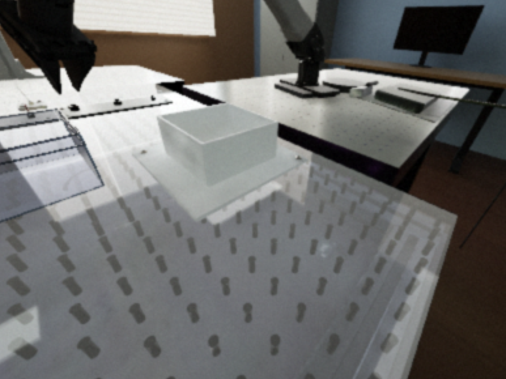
the white container at (221, 154) physical width: 0.156 m.
depth of the white container at (221, 154): 0.229 m.
the clear container at (35, 145) depth value: 0.181 m.
